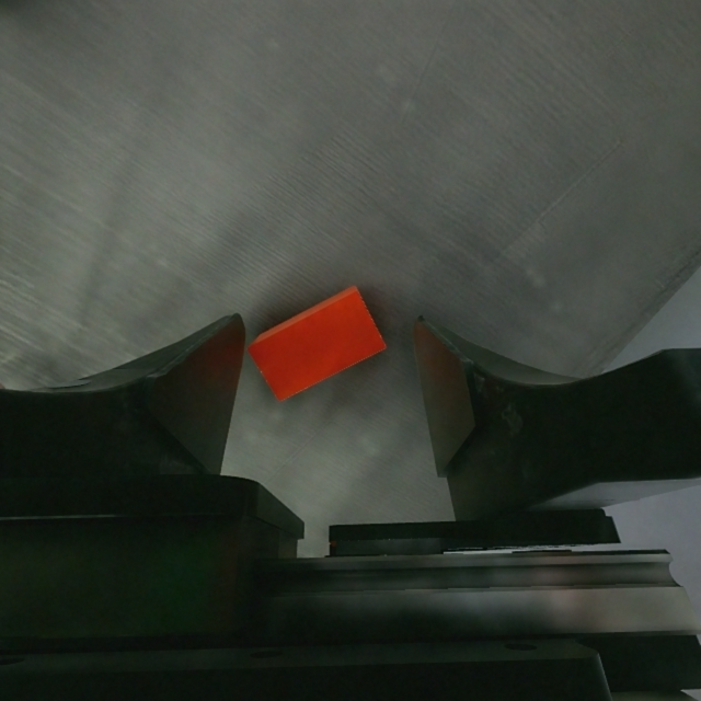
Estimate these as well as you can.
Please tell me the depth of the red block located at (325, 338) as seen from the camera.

approximately 143 mm

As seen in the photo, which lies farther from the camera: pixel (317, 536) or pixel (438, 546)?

pixel (317, 536)

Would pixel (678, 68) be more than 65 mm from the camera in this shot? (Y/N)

Y

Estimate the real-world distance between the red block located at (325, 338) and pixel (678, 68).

approximately 177 mm

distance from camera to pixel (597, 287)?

approximately 165 mm

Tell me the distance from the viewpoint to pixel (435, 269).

approximately 161 mm

